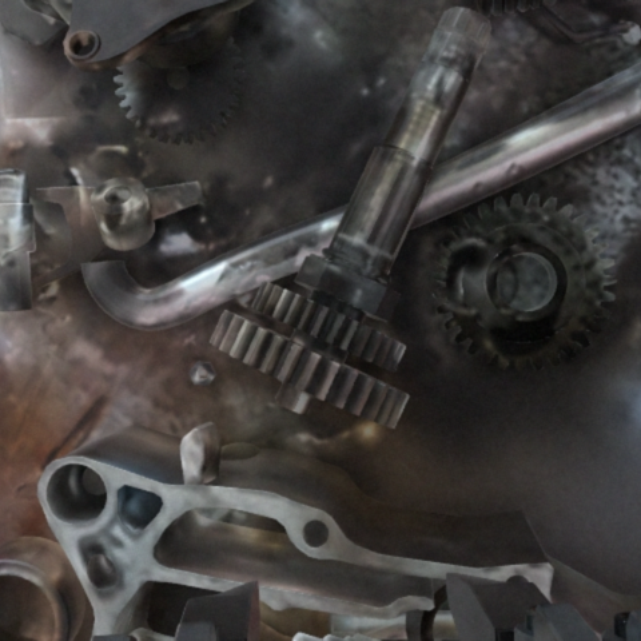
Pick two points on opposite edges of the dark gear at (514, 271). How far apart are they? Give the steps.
Actual span ≈ 5.5 cm
Opposite edges: (464, 222), (588, 345)
Span in the image = √((588 − 464)² + (345 − 222)²) = 175 px
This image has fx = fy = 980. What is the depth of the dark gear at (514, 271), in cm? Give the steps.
Distance = focal length × actual span / span in the image = 980 × 5.5 / 175 = 30.8 cm
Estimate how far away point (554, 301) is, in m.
0.298
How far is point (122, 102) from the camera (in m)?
0.326
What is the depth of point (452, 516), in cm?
32.2
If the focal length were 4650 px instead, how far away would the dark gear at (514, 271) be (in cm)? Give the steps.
Distance = focal length × actual span / span in the image = 4650 × 5.5 / 175 = 146.1 cm
